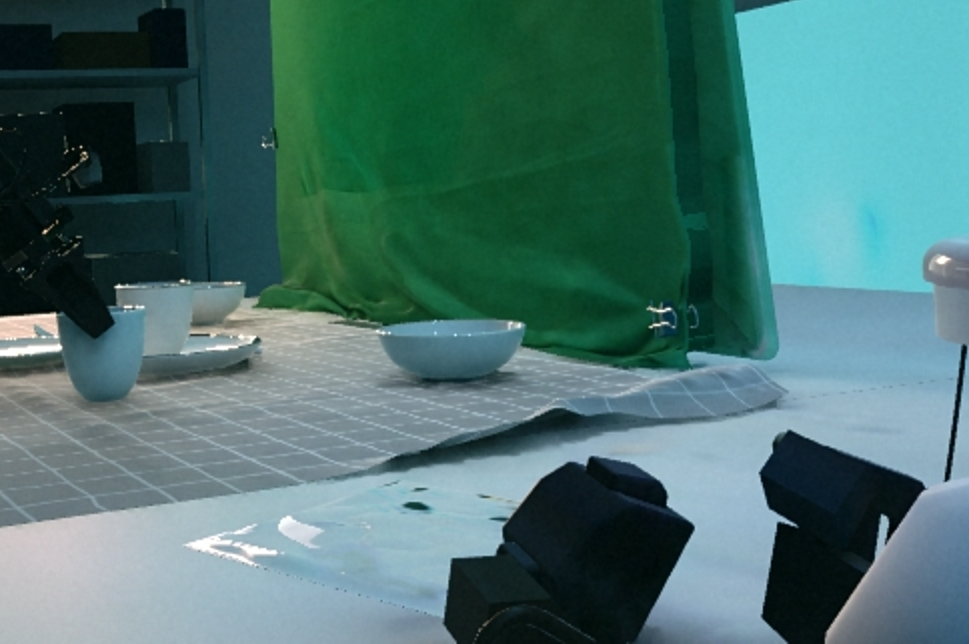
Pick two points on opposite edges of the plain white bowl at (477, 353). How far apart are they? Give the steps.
True span ≈ 10.9 cm
Opposite edges: (386, 352), (516, 352)
Span in pixels = 516 - 386 = 130 px
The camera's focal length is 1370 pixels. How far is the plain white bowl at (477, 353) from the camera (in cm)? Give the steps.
Depth = focal length · true span / span in pixels = 1370 · 10.9 / 130 = 114.9 cm
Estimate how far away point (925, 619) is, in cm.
19.9
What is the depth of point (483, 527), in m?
0.646
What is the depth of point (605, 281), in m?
1.248
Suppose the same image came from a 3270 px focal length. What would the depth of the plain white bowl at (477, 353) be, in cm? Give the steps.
Depth = focal length · true span / span in pixels = 3270 · 10.9 / 130 = 274.2 cm
